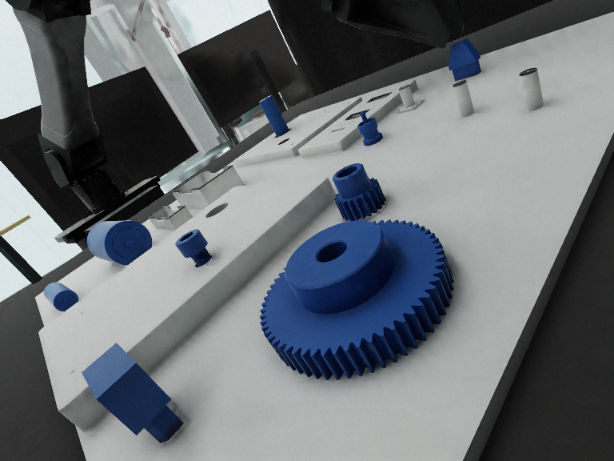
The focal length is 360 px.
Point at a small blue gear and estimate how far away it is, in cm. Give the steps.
Position in the image: (363, 201)
Edges: (345, 167), (368, 216)
Size in pixels = sqrt((368 - 345)^2 + (216 - 167)^2) = 54 px
Real size: about 2.6 cm
Depth = focal length * real size / size in pixels = 360 * 2.6 / 54 = 17.3 cm
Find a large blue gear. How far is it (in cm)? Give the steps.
Position in the image: (394, 294)
Edges: (268, 341), (445, 253)
Size in pixels = sqrt((445 - 268)^2 + (341 - 253)^2) = 198 px
Real size: about 5.8 cm
Depth = focal length * real size / size in pixels = 360 * 5.8 / 198 = 10.5 cm
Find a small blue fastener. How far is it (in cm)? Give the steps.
Position in the image: (190, 246)
Edges: (184, 234), (206, 262)
Size in pixels = sqrt((206 - 184)^2 + (262 - 234)^2) = 36 px
Real size: about 1.7 cm
Depth = focal length * real size / size in pixels = 360 * 1.7 / 36 = 17.0 cm
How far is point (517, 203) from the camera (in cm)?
12.4
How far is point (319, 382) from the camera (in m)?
0.098
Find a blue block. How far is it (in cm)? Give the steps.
Position in the image: (468, 67)
Edges: (457, 41), (469, 76)
Size in pixels = sqrt((469 - 457)^2 + (76 - 41)^2) = 37 px
Real size: about 2.7 cm
Depth = focal length * real size / size in pixels = 360 * 2.7 / 37 = 26.3 cm
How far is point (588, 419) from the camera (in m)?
0.069
